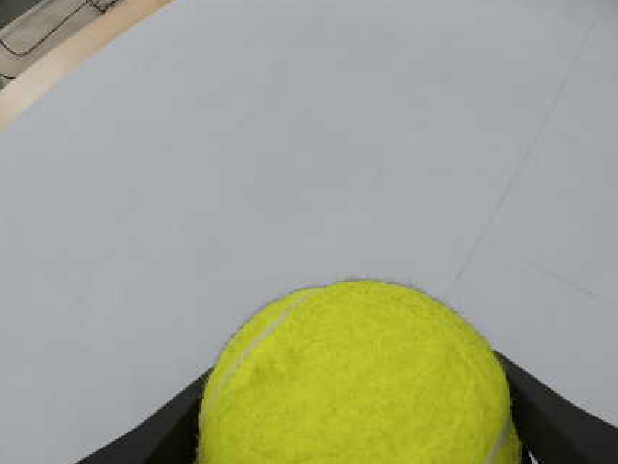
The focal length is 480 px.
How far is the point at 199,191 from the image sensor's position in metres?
0.222

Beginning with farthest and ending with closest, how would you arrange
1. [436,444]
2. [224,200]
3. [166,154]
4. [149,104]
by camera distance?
[149,104] > [166,154] > [224,200] > [436,444]

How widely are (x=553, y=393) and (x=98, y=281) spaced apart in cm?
18.5

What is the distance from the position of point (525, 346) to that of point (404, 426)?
0.118m

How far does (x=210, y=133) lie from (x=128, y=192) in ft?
0.173

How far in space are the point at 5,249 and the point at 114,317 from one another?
0.288 feet

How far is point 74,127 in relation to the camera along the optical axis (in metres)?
0.266

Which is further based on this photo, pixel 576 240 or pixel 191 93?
pixel 191 93

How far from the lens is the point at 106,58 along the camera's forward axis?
1.019ft

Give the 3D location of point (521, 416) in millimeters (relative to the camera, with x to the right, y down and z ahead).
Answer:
(37, 33, 75)

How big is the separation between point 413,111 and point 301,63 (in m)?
0.079

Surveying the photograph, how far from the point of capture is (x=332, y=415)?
0.212 ft

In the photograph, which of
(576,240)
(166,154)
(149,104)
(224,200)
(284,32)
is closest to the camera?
(576,240)

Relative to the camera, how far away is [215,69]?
0.282m

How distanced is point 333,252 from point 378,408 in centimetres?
13.0

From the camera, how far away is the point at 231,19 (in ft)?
1.049

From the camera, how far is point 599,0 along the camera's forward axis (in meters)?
0.320

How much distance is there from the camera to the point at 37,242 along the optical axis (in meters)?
0.216

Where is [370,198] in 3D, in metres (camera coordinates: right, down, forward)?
(0.027, -0.015, 0.208)

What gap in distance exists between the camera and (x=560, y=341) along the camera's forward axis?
0.522 ft

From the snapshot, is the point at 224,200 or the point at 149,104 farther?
the point at 149,104

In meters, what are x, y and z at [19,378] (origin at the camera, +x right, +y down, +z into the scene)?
(-0.126, 0.060, 0.173)
